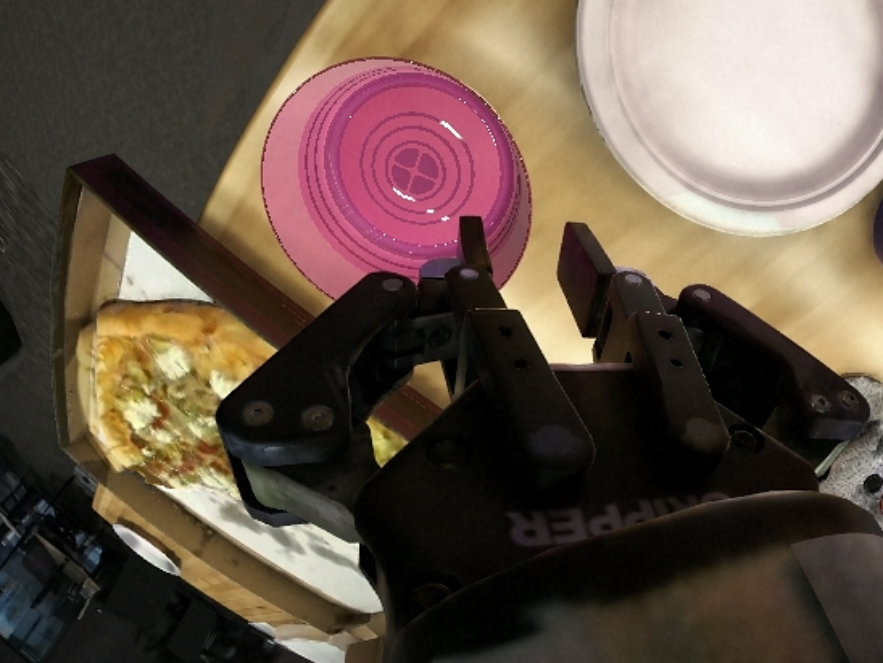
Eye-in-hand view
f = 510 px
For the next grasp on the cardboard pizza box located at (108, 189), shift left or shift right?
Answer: Left
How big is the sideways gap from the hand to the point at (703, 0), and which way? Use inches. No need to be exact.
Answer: Right: 3 in
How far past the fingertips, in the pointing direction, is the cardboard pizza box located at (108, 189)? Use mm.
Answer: 103 mm
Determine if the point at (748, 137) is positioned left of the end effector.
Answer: No
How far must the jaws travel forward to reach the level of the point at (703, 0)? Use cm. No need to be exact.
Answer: 4 cm
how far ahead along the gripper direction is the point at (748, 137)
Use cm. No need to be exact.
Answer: 3 cm
